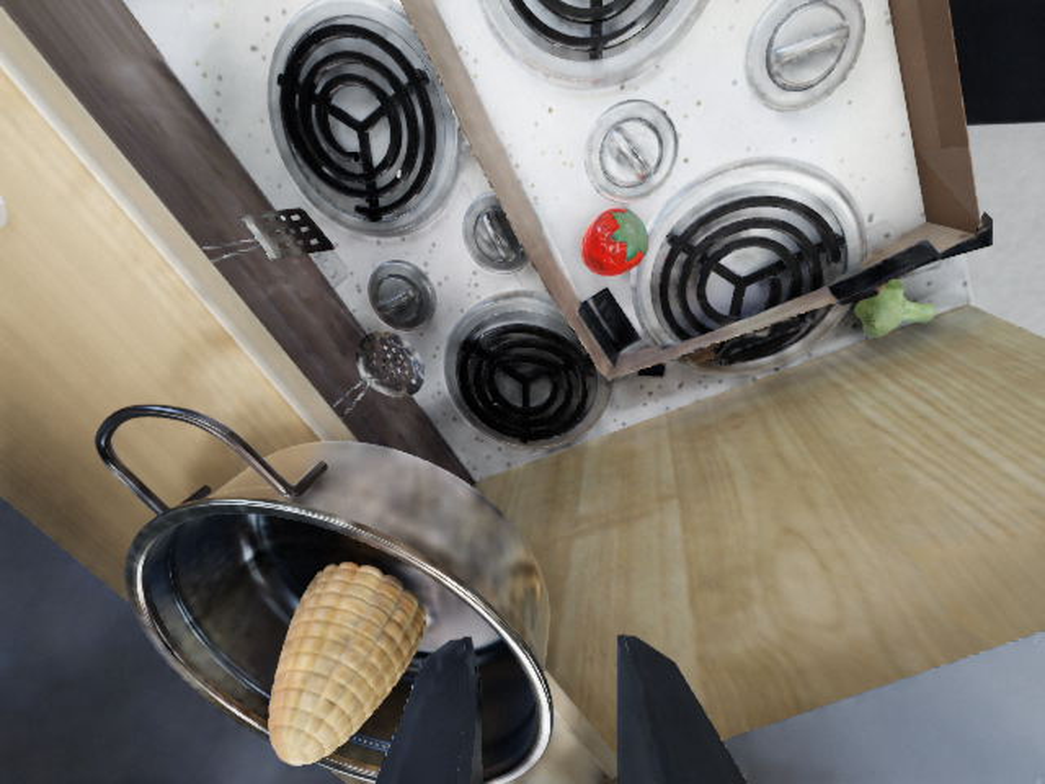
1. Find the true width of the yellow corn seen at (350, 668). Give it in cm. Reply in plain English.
About 2.9 cm.
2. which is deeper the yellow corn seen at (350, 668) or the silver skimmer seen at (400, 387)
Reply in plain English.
It would be the silver skimmer.
